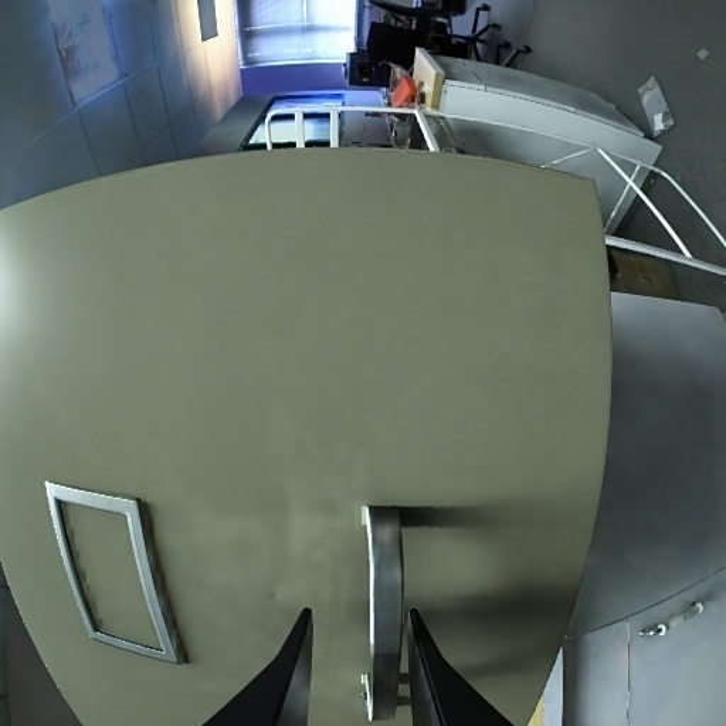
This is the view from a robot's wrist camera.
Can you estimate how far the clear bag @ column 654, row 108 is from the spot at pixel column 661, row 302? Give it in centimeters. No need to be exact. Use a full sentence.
The segment joining the spot at pixel column 661, row 302 and the clear bag @ column 654, row 108 has a length of 93cm.
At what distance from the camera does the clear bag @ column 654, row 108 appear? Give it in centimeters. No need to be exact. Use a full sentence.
The clear bag @ column 654, row 108 lies at roughly 84cm from the camera.
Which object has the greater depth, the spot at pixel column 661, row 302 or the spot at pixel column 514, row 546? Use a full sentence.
Measured from the camera, the farther of the spot at pixel column 661, row 302 and the spot at pixel column 514, row 546 is the spot at pixel column 661, row 302.
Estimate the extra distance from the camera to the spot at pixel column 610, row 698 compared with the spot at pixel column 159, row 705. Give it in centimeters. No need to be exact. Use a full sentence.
The difference in camera distance, the spot at pixel column 610, row 698 minus the spot at pixel column 159, row 705, is 15cm.
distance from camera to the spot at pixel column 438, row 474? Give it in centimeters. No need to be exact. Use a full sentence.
The distance from the camera to the spot at pixel column 438, row 474 is 12cm.
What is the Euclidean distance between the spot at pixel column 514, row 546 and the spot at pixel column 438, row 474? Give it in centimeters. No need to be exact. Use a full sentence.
The segment joining the spot at pixel column 514, row 546 and the spot at pixel column 438, row 474 has a length of 5cm.
